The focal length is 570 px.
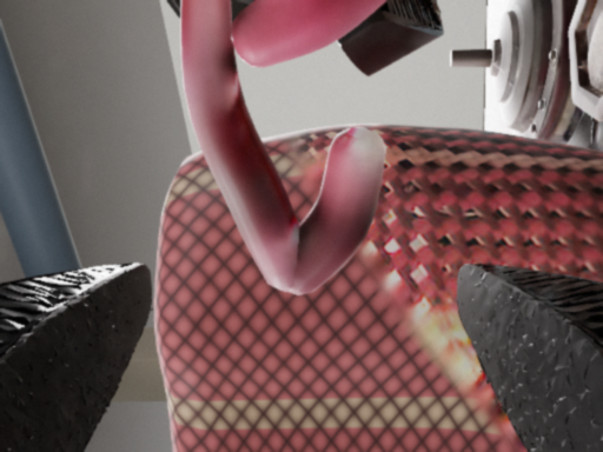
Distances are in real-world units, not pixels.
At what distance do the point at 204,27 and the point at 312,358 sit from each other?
16.1 centimetres

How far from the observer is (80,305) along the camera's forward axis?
0.294ft

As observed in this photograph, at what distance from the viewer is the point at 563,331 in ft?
0.261

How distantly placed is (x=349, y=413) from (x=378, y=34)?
175mm

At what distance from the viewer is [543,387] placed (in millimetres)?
86

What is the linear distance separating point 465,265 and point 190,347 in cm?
16.8

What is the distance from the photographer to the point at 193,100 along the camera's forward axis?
142mm

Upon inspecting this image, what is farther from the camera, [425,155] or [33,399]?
[425,155]

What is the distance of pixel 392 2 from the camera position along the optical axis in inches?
5.59

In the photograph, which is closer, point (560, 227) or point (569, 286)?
point (569, 286)

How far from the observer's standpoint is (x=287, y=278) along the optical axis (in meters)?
0.173

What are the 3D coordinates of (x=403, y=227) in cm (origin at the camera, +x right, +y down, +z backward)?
(4.4, 0.1, -24.5)

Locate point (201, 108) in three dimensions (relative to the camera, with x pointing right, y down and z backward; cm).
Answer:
(-2.5, -2.9, -14.2)

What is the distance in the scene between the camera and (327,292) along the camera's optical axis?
0.806ft

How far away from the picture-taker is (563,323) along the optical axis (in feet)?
0.261

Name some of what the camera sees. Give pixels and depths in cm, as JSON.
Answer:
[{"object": "pinkish-red bent handle", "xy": [246, 178], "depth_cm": 15.4}]

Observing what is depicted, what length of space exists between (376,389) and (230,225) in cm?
9.9

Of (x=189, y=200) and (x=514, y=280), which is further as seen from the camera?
(x=189, y=200)
